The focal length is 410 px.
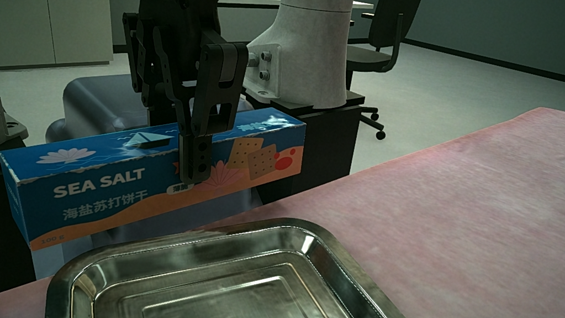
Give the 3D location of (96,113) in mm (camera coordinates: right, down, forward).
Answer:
(-215, -52, 475)

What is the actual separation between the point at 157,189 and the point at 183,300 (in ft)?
0.250

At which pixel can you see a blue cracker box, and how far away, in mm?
(83, 175), 246 mm

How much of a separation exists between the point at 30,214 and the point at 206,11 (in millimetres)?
155

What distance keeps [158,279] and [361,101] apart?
50.9 centimetres

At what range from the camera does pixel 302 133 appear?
0.353m

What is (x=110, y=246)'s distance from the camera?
27.2cm

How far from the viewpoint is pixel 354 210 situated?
380mm

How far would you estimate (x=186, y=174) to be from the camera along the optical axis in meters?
0.286

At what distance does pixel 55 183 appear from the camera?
23.8 centimetres

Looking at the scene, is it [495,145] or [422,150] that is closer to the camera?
[422,150]

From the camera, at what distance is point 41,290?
25.5 centimetres

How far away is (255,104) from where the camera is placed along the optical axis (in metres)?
0.683

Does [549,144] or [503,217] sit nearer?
[503,217]

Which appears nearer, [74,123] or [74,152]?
[74,152]

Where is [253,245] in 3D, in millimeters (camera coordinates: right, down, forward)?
(-22, 64, 303)

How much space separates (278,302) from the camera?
0.263 meters

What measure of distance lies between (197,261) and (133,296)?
4.7 cm
